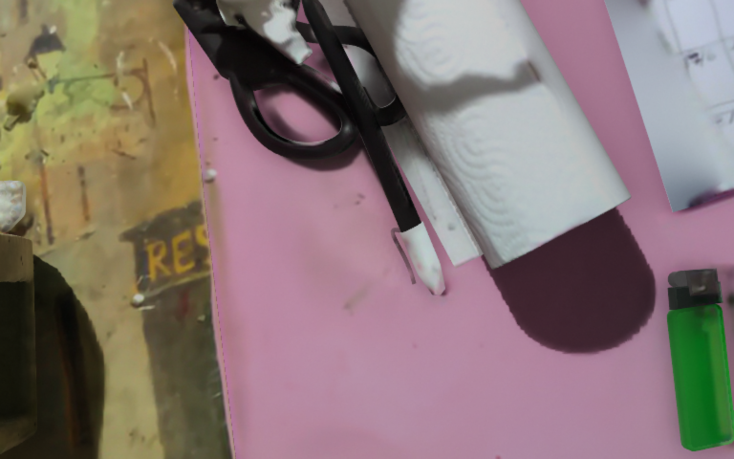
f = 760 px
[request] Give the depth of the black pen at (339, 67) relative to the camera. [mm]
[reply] I'd say 359 mm.
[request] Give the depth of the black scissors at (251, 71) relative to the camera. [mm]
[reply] I'd say 366 mm.
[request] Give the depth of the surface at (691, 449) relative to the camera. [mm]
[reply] I'd say 345 mm.
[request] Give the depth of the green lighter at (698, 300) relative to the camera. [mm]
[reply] I'd say 352 mm.
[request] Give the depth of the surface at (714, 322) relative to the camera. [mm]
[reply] I'd say 351 mm.
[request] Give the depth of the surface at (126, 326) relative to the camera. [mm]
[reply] I'd say 363 mm.
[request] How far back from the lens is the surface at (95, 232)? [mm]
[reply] 368 mm, roughly.
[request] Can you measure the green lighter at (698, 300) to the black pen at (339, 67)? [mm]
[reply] Around 200 mm, point to point.
